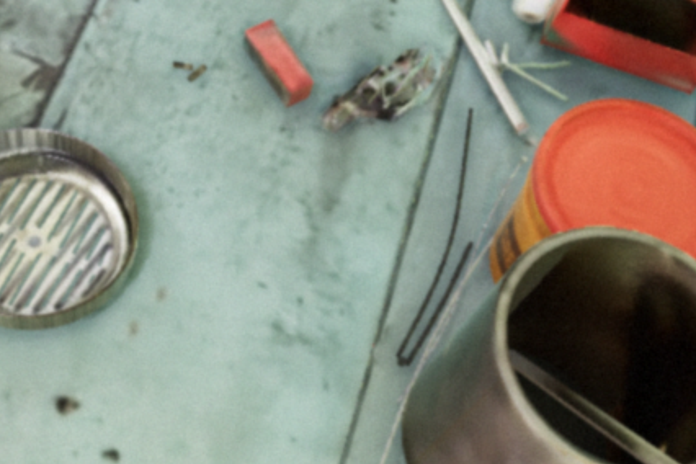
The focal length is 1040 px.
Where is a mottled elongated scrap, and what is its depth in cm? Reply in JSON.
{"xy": [415, 72], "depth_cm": 62.5}
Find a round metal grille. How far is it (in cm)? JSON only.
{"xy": [97, 178], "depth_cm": 59.0}
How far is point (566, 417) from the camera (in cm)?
56.6
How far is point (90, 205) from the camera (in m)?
0.59
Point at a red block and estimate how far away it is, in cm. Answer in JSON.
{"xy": [298, 89], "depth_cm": 62.2}
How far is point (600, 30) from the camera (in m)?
0.65
